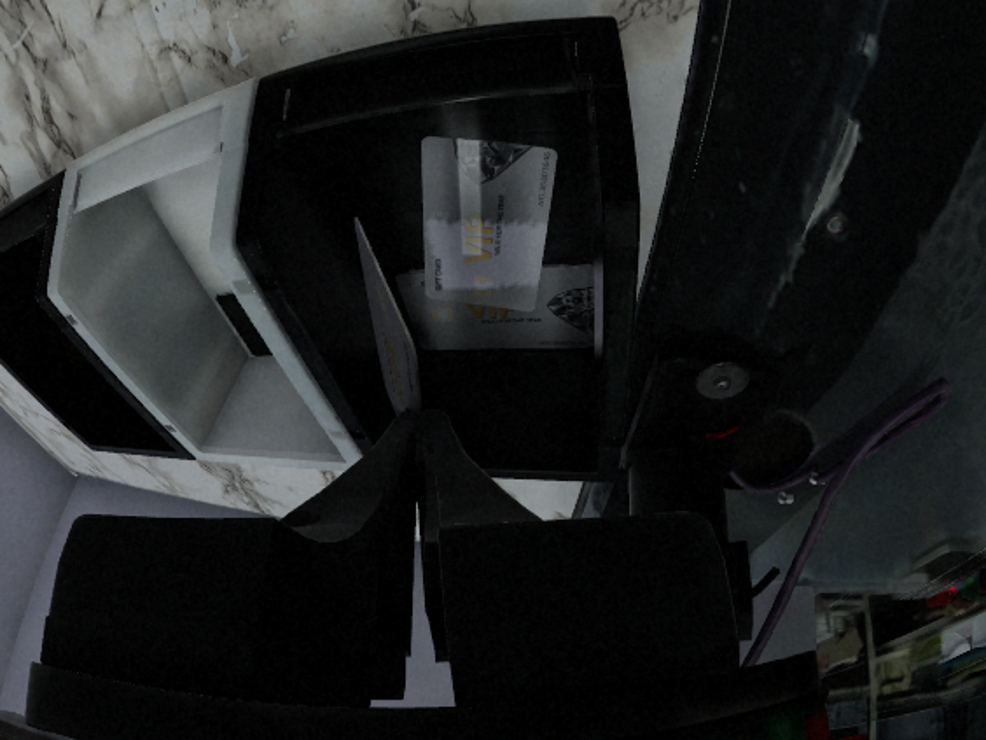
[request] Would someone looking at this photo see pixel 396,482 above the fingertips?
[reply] no
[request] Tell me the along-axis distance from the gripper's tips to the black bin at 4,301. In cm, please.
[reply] about 12.2 cm
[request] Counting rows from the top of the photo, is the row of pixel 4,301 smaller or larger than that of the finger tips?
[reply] smaller
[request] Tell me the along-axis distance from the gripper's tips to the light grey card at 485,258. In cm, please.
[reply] about 10.3 cm
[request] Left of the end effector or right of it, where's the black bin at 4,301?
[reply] left
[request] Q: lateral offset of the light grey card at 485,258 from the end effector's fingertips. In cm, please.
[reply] right: 2.6 cm
